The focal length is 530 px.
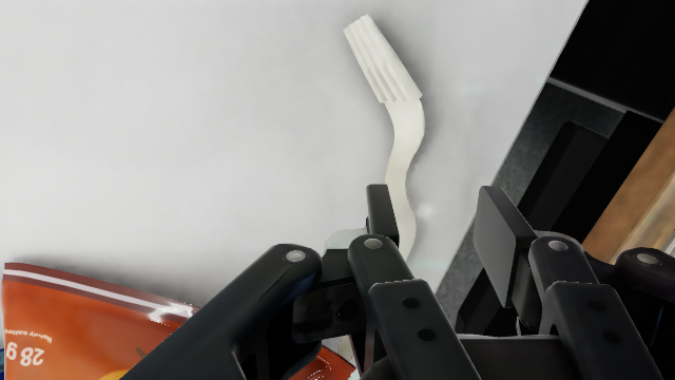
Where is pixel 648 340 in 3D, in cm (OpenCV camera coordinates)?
(7.1, 3.4, 12.1)

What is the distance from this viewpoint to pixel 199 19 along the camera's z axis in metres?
0.17

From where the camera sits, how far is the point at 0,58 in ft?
0.56

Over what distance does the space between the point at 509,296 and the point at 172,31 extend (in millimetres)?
133

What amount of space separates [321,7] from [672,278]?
12.9 cm

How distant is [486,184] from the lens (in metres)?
0.21

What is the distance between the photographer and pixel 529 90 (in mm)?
201

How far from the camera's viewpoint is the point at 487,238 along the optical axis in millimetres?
159

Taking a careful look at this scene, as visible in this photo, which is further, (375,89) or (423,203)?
(423,203)

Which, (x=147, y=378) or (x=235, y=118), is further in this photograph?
(x=235, y=118)

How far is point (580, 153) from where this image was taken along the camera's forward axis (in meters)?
0.42

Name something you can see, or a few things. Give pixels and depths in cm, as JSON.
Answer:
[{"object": "cream fork", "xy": [386, 83], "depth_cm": 18.3}]

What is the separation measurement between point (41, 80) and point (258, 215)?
0.09m

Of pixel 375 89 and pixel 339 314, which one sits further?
pixel 375 89

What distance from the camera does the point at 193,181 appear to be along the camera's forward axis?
19.6 cm

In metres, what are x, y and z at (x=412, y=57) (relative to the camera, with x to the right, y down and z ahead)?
(0.027, -0.048, 0.190)

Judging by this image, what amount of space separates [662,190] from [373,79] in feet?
0.64

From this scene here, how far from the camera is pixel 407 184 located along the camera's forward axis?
20.9cm
